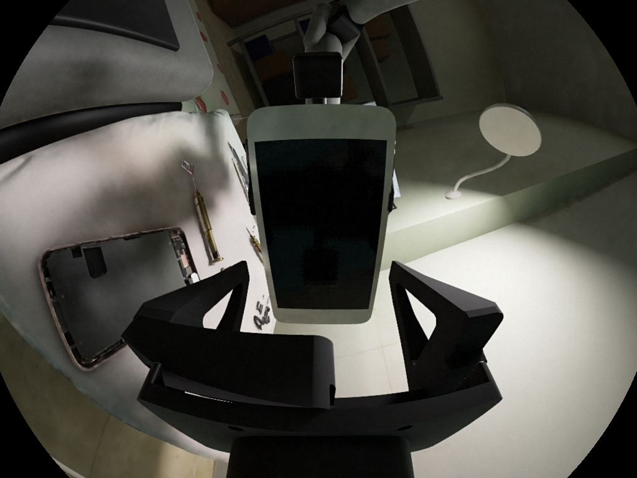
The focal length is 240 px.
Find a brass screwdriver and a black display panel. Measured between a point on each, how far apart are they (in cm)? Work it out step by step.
Brass screwdriver: at (206, 226), depth ≈ 26.4 cm
Black display panel: at (297, 203), depth ≈ 13.2 cm
Difference across the image ≈ 12.2 cm
Depth difference = 26.4 - 13.2 = 13.2 cm
Distance = √(difference across the image² + depth difference²) = √(12.2² + 13.2²) = 18.0 cm
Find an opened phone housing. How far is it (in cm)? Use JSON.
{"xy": [173, 233], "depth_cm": 21.4}
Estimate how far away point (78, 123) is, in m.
0.130
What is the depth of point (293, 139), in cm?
11.4
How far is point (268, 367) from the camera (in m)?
0.054
